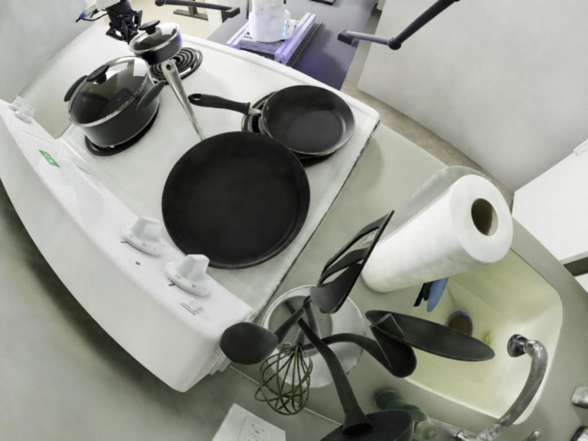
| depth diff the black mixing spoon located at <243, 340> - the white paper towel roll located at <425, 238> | -5.3 centimeters |
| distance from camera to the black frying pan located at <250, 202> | 50.4 centimeters |
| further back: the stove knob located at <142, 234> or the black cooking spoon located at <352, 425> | the stove knob |
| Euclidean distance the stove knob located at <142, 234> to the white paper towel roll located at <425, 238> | 30.0 centimeters |
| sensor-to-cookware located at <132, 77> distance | 45.9 centimeters |
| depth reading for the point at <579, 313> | 46.9 centimeters |
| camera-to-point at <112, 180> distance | 51.6 centimeters |
